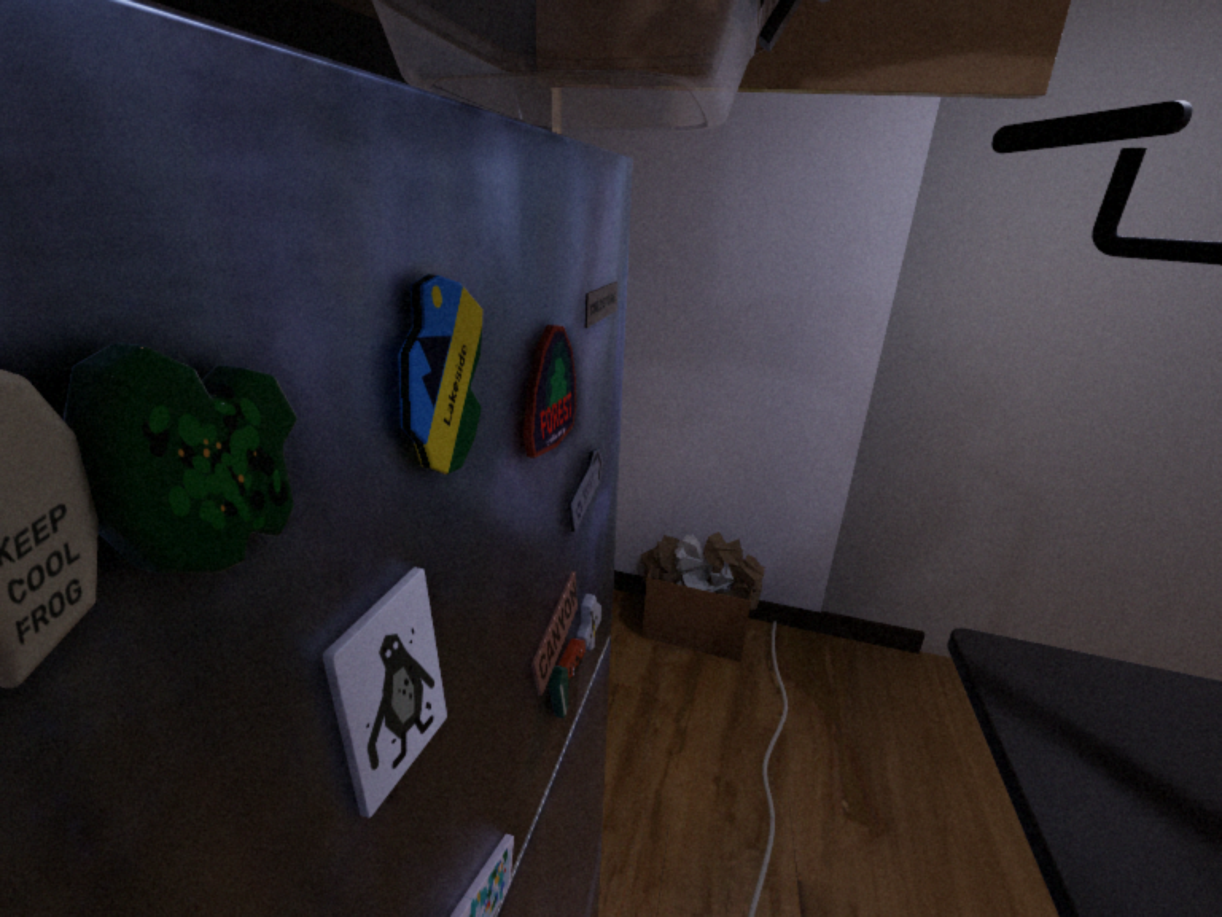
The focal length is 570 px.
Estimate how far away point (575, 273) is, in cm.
36.2
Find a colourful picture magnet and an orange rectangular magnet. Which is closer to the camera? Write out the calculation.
Colourful picture magnet: at (494, 889), depth ≈ 36.0 cm
Orange rectangular magnet: at (560, 613), depth ≈ 42.6 cm
Depths: 36.0 < 42.6
Answer: colourful picture magnet
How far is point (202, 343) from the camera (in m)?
0.130
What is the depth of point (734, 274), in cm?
196.1
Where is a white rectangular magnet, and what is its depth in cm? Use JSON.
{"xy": [395, 669], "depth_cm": 21.7}
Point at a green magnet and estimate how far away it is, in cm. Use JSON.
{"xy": [118, 459], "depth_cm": 10.5}
